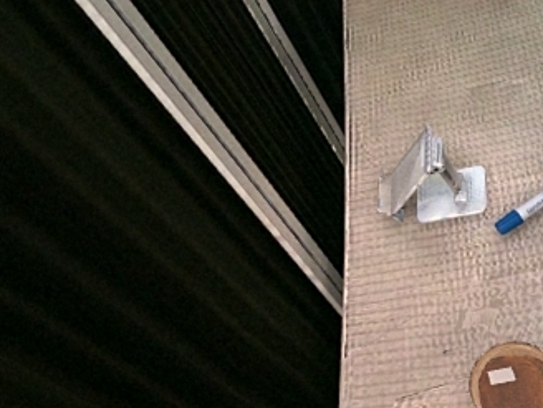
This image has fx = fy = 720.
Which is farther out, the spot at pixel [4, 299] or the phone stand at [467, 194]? The phone stand at [467, 194].
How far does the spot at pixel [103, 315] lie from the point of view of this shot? 50.0 centimeters.
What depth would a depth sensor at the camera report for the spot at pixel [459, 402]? 70.5 centimeters.
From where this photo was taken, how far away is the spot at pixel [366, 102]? 95.1 centimeters.
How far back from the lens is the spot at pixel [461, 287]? 76.3 centimeters.
